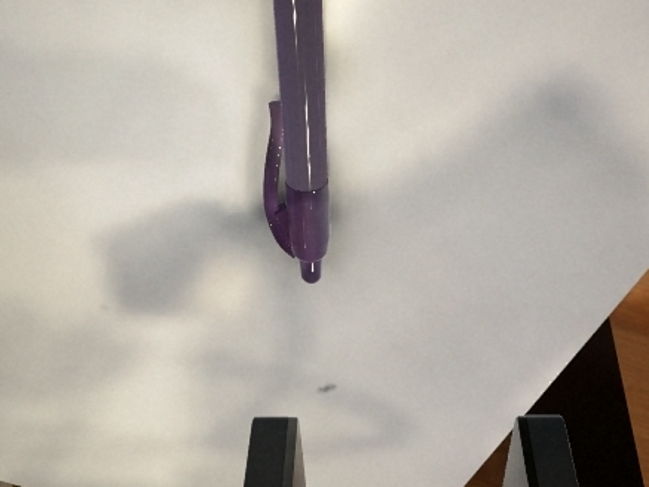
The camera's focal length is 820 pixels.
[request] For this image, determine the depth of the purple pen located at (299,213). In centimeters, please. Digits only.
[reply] 20.0
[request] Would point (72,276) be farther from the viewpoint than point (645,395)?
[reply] No
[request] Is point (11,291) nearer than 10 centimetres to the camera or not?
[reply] No
